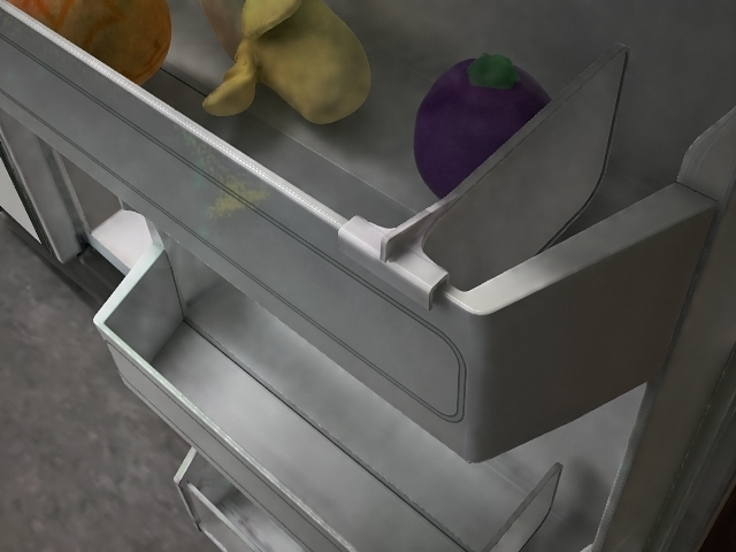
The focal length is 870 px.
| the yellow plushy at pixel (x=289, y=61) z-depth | 0.432 m |
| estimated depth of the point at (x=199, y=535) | 1.240 m |
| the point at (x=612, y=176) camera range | 0.414 m |
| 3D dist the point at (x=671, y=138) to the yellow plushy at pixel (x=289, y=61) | 0.185 m |
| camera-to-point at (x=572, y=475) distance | 0.626 m |
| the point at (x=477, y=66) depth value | 0.369 m |
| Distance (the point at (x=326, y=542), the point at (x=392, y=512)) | 0.090 m |
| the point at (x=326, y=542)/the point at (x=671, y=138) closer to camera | the point at (x=671, y=138) |
